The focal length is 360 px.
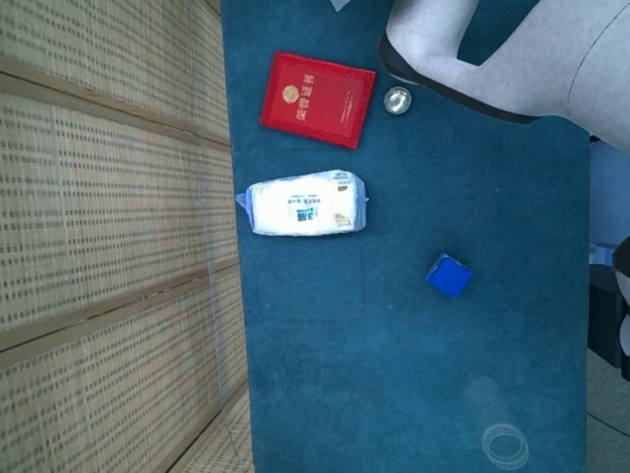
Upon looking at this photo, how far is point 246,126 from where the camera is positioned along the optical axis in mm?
795

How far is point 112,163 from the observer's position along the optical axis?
2.892ft

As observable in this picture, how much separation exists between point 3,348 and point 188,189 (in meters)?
0.679

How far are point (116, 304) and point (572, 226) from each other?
1.004m

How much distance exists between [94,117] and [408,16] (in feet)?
2.440

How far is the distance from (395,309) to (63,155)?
768 mm

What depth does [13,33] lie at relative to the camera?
66.1 cm

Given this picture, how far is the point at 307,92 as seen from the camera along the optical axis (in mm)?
747

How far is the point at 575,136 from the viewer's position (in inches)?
25.78

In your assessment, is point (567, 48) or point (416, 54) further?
point (416, 54)

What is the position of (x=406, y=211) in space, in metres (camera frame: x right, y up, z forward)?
(0.186, 0.051, 0.734)

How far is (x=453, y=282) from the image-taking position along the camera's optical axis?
0.673 m

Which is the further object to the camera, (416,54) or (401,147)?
(401,147)

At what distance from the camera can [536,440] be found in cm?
71.5

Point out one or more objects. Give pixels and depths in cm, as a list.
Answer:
- white tissue pack [338, 189]: 66.7 cm
- red certificate booklet [325, 108]: 74.2 cm
- small metal strainer [394, 98]: 71.9 cm
- clear cylindrical container [493, 433]: 55.5 cm
- small blue block [441, 274]: 67.6 cm

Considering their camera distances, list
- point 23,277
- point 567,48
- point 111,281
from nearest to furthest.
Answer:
1. point 567,48
2. point 23,277
3. point 111,281

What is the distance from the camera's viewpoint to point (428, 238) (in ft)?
2.390

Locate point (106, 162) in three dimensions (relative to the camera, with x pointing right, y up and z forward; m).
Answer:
(-0.500, 0.179, 0.864)
